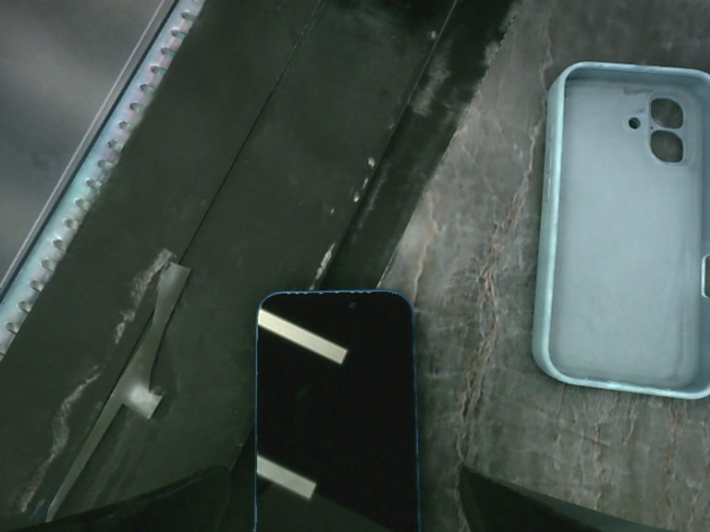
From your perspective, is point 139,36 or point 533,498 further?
point 139,36

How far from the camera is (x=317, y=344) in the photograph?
0.138 m

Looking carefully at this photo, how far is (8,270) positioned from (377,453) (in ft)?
0.626

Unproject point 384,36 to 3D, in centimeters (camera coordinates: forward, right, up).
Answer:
(16.2, 1.5, 11.9)

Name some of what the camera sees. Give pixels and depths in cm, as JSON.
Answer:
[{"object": "black phone", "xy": [331, 374], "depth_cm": 13.7}, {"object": "light blue phone case", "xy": [601, 325], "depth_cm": 14.6}]

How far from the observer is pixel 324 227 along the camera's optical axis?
153 mm

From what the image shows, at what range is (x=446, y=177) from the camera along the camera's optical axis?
157mm

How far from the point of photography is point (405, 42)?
162 mm

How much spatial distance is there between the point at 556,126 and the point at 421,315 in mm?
109

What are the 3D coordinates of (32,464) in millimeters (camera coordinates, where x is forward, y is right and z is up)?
(142, -146, -90)

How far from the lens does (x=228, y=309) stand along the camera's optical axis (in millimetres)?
149

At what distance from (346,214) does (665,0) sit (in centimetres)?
20.4

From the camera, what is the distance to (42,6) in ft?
0.528

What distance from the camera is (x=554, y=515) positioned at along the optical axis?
66 millimetres

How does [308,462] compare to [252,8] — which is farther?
[252,8]

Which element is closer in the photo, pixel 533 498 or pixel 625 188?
pixel 533 498

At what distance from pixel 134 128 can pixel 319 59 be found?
0.326ft

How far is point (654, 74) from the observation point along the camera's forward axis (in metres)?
0.151
